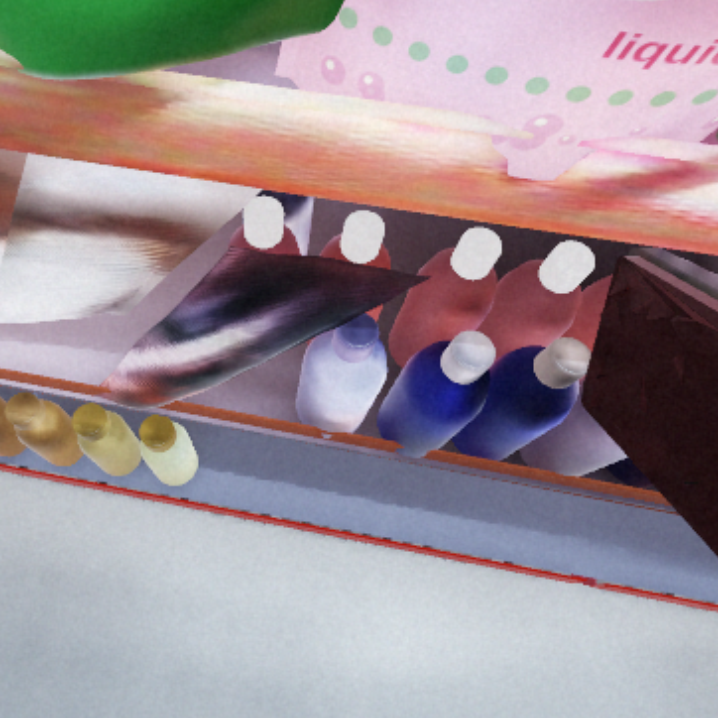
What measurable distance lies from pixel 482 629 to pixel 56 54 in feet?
3.027

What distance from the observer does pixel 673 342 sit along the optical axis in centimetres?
7.0

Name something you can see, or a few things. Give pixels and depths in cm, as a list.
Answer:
- dark pouch (272, 304): 35.3 cm

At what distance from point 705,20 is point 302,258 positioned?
19.4 cm

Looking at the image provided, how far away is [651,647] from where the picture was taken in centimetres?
95.4

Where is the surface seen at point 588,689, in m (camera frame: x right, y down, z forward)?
(0.303, 0.452, 0.918)

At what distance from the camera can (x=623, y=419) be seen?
0.078 m

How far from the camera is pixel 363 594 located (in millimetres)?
913

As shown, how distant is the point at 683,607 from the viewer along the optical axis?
0.983m

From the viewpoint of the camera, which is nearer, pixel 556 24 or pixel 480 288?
pixel 556 24

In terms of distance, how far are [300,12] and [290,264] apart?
5.73 inches

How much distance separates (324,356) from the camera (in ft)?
1.365

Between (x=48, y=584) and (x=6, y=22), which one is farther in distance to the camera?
(x=48, y=584)

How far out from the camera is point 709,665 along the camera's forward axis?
95.8 cm

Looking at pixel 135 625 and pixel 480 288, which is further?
pixel 135 625

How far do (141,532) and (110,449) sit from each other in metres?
0.238

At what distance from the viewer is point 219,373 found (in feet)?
1.409

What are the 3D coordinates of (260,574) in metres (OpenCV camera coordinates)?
(-0.152, 0.314, 0.898)
